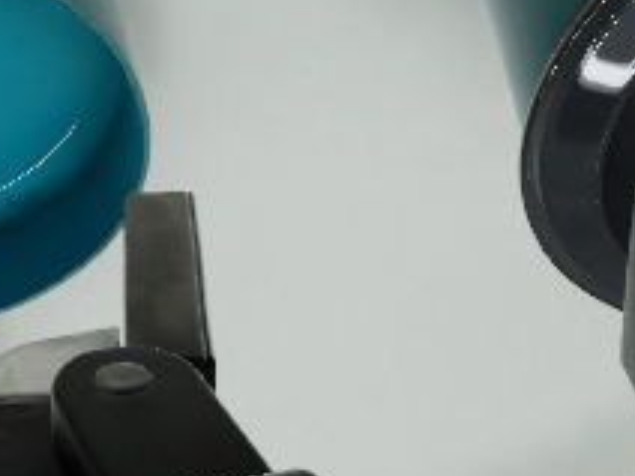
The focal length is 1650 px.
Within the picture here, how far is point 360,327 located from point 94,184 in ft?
0.347

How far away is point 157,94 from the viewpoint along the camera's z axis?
35.5cm

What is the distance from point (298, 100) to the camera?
1.195ft

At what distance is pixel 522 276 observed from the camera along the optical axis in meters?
0.428

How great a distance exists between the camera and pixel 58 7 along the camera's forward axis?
327 millimetres

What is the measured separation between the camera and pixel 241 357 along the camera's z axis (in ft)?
1.425

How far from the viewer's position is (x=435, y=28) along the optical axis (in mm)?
355

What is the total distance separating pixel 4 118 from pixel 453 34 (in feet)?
0.321

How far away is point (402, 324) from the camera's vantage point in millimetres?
435

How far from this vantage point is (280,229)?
1.302 feet

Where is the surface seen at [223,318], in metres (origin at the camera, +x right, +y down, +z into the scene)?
(-0.024, 0.021, 0.420)

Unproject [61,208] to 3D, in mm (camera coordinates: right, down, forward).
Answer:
(-56, -7, 360)

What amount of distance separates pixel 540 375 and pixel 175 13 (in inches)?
6.95

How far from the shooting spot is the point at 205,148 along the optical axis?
0.371 meters

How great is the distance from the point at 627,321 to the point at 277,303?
0.815 feet

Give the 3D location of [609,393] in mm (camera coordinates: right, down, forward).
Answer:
(82, 44, 477)
